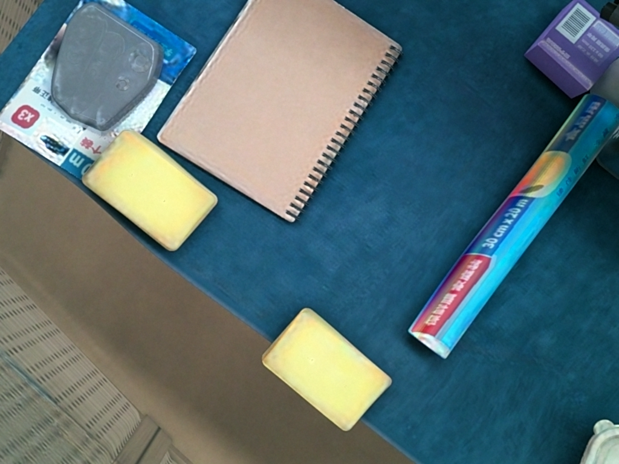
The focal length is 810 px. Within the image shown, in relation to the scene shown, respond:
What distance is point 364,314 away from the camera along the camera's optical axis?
2.696ft

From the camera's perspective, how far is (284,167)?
0.81 meters

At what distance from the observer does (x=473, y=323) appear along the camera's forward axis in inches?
32.50

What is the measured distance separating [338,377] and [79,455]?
544mm

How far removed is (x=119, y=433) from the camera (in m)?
1.35

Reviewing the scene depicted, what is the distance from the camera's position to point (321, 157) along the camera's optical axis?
811 millimetres

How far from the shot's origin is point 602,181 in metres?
0.83

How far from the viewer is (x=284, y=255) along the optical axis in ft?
2.69

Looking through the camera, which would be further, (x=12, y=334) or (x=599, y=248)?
(x=12, y=334)

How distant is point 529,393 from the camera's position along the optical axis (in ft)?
2.71

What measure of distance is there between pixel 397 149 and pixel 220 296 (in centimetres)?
23.2

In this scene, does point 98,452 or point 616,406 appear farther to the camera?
point 98,452

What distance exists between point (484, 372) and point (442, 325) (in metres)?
0.09

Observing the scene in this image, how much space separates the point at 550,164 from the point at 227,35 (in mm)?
342

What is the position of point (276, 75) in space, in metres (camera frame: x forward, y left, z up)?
(0.811, 0.033, 0.156)

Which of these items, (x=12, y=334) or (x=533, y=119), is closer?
(x=533, y=119)

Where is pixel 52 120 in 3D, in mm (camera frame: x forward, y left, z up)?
(811, 256, 111)
